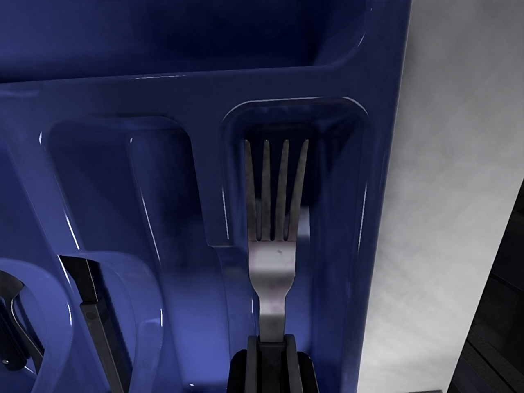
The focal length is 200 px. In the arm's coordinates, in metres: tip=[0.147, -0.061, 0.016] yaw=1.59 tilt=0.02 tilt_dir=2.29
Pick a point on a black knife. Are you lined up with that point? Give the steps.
Black knife: pixel (89, 290)
Going straight down, the gripper lands at: (266, 276)
Gap right in the image ~ -0.122 m
Gap up in the image ~ -0.003 m
Image right, in the arm's axes = (cos(yaw), sin(yaw)) = (cos(1.59), sin(1.59)) = (-0.019, 1.000)
Image up, in the arm's axes = (-sin(yaw), cos(yaw)) = (-1.000, -0.019)
Move = gap right * image right + gap up * image up = -0.122 * (-0.019, 1.000) + (-0.003) * (-1.000, -0.019) = (0.005, -0.122) m
New position = tip + move = (0.147, -0.061) + (0.005, -0.122) = (0.152, -0.183) m
Distance to move = sqrt(0.005**2 + (-0.122)**2) = 0.122 m
Lined up (within 0.02 m)? 0.122 >= 0.02, so no
